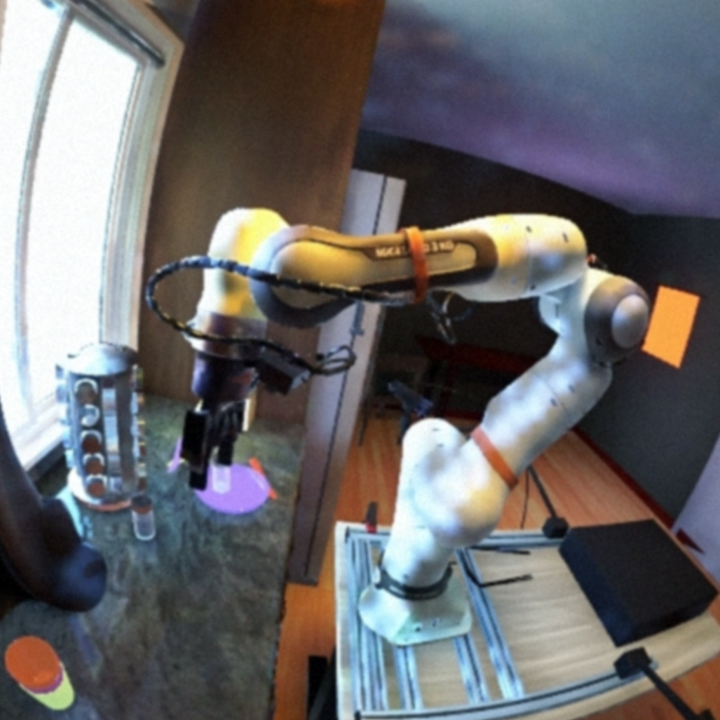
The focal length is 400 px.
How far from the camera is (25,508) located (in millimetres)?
503

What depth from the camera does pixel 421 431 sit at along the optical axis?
2.042ft

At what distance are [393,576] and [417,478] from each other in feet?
0.656

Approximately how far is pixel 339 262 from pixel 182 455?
276mm

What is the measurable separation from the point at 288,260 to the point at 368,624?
651 mm

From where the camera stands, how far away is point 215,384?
17.61 inches

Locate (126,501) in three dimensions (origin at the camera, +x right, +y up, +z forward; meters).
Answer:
(-0.512, -0.322, 0.751)

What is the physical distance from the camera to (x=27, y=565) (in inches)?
16.95

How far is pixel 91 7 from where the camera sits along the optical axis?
1.580ft

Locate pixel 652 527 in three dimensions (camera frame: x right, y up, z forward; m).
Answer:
(0.876, -0.520, 0.916)

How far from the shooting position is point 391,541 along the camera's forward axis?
0.611 meters

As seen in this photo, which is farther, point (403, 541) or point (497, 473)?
point (403, 541)

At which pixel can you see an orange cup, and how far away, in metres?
[37,658], 0.320 metres

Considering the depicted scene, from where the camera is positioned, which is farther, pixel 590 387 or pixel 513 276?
pixel 590 387

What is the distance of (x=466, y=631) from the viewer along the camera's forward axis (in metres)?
0.631

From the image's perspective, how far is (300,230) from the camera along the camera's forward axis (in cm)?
35.9

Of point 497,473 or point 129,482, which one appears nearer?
point 497,473

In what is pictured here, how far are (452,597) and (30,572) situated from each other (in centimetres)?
72.5
